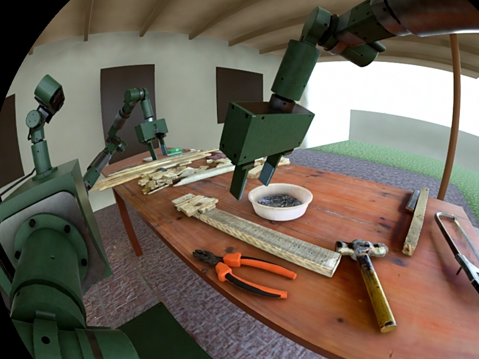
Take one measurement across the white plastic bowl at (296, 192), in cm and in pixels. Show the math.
Physical size ≈ 15.0 cm
Edges: (251, 201), (310, 201)
Apparent size = 310 - 251 = 59 px
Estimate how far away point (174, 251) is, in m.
0.40
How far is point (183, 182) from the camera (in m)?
0.74
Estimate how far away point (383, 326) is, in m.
0.19
